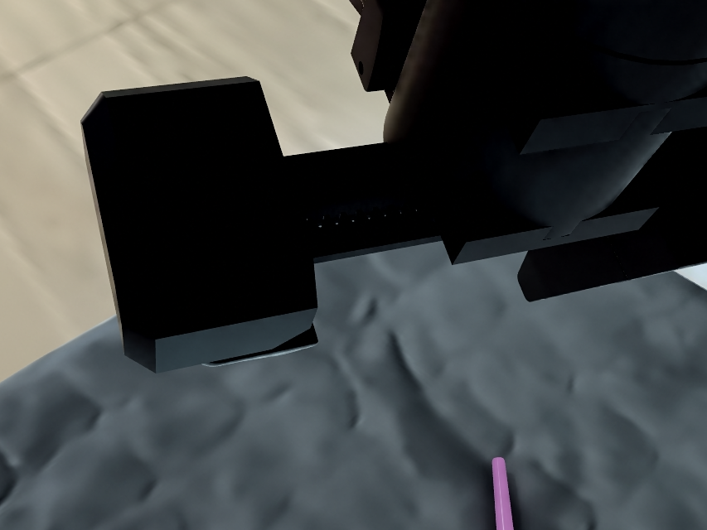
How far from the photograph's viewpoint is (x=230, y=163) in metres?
0.18

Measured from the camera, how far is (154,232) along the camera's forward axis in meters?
0.17

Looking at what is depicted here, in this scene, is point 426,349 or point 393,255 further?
point 393,255

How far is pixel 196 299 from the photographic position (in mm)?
170

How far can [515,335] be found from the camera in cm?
41.4

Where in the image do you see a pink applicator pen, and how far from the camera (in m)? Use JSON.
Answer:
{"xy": [499, 492], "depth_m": 0.355}

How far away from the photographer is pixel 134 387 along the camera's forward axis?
406 millimetres

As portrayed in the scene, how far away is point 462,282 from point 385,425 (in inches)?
3.47

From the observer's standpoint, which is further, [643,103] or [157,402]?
[157,402]

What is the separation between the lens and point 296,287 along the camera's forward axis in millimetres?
177

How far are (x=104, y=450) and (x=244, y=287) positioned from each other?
0.24 meters

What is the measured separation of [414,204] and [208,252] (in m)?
0.05

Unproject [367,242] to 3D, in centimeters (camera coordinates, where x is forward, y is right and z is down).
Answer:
(19.4, 0.3, -0.5)

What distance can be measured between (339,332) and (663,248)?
0.21 m

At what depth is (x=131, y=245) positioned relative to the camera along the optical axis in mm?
169

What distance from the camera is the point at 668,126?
15.9cm

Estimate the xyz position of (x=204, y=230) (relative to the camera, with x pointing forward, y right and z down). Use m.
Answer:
(0.173, -0.030, -0.007)

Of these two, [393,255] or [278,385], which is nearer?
[278,385]
